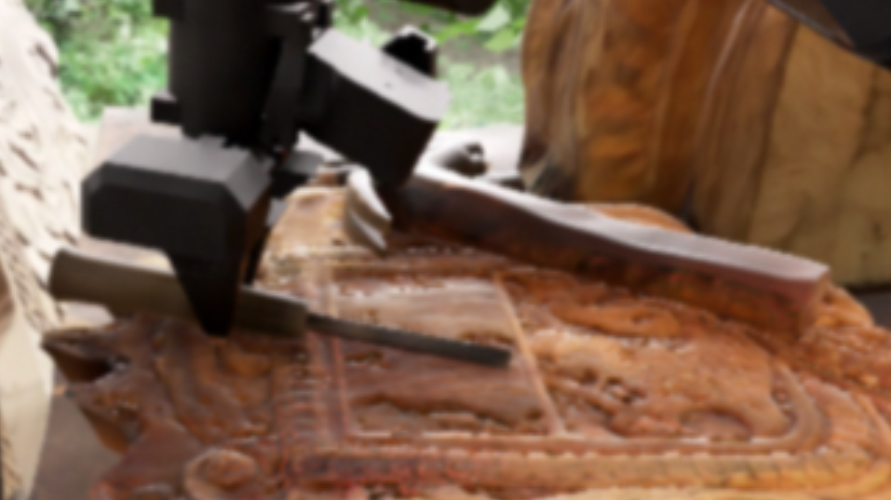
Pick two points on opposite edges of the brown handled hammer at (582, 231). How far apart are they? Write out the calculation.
True size ≈ 23.7 cm
Edges: (346, 189), (829, 276)
Size in the image = √((829 - 346)² + (276 - 189)²) = 491 px
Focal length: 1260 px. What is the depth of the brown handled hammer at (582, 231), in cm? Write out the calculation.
Depth = focal length × true size / size in the image = 1260 × 23.7 / 491 = 60.8 cm
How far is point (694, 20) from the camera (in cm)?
74.3
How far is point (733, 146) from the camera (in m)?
0.732
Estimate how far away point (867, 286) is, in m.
0.804
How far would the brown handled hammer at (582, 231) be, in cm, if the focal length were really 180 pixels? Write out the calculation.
Depth = focal length × true size / size in the image = 180 × 23.7 / 491 = 8.7 cm
